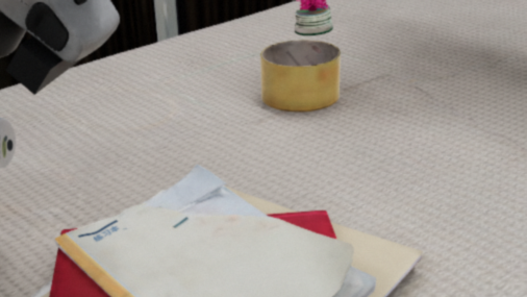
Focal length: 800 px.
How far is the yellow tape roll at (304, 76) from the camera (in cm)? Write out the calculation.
True size: about 8.6 cm
Opposite edges: (261, 76), (339, 76)
Apparent size = 339 - 261 = 78 px
Depth = focal length * true size / apparent size = 800 * 8.6 / 78 = 88.2 cm
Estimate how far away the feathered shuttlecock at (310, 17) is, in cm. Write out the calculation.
True size: about 3.7 cm
Opposite edges: (295, 17), (330, 17)
Apparent size = 330 - 295 = 35 px
Depth = focal length * true size / apparent size = 800 * 3.7 / 35 = 84.6 cm
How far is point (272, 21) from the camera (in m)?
1.173
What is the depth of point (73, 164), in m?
0.820
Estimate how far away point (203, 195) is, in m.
0.657
